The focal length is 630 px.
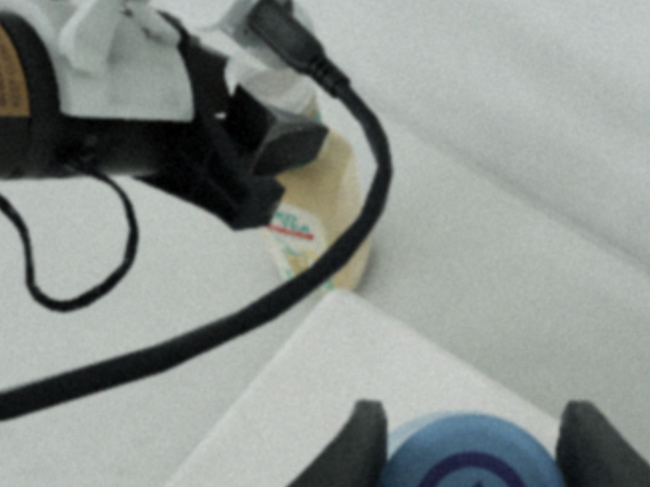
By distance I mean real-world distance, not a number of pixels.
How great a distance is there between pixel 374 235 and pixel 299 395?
222 mm

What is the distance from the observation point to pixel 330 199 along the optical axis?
0.380 m

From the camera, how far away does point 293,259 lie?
1.458 feet

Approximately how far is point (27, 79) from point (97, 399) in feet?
0.982

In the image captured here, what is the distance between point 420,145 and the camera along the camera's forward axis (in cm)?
54.4

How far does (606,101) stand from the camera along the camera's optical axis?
0.366 meters

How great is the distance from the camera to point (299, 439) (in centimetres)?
29.7

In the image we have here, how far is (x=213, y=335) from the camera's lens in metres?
0.125

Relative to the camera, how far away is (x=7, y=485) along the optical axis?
460mm

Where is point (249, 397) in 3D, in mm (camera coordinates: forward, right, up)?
(311, -32, -73)

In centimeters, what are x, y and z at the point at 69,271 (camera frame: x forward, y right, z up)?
(53.3, -18.2, -2.3)

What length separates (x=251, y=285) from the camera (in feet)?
1.652

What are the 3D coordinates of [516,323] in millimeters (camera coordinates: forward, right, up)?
(454, 145, -61)

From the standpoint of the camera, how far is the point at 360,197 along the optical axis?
0.431 meters

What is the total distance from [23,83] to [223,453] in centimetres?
16.8
